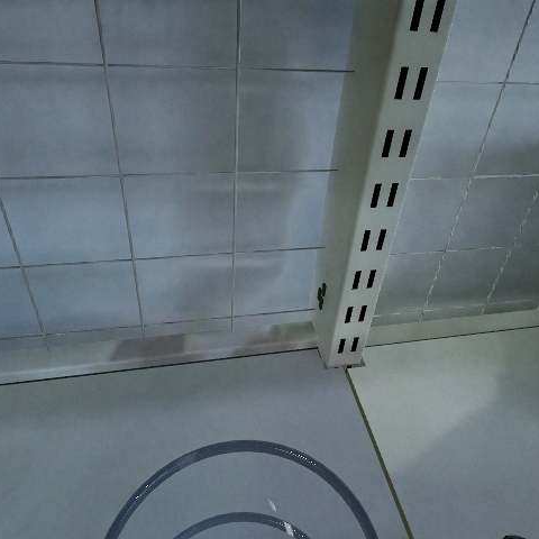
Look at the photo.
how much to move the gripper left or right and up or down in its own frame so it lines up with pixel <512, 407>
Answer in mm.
185 right and 160 down

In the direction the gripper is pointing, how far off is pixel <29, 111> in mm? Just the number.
250

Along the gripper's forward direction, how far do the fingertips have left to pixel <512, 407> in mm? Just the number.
228

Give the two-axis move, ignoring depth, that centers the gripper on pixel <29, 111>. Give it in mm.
135 left and 54 up

